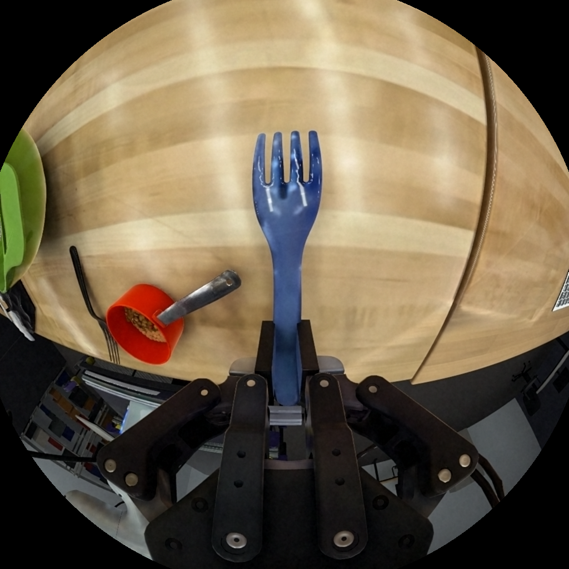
Measured in 3D, the distance from the fork near (75, 261) to the blue plastic utensil near (293, 225) is 25 cm.
Measured in 3D, the distance from point (198, 126) to the red measuring cup near (130, 340) is 21 cm.
Measured in 3D, the distance from point (324, 242) to point (139, 279) is 17 cm.
